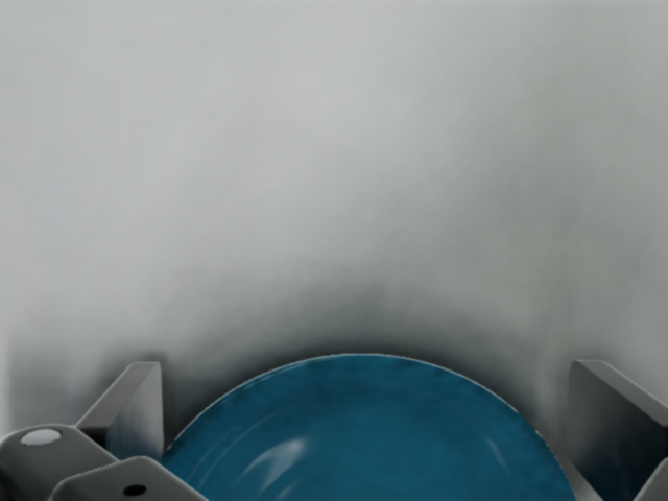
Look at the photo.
Measured in 3D, the distance from the spot at <658, 361> to the spot at <76, 171> is 13.2 cm.
The spot at <658, 361> appears at a camera distance of 15.1 cm.
Seen from the camera, the spot at <569, 127> lies at a depth of 14.2 cm.
The camera is separated from the spot at <85, 133> by 13.9 cm.
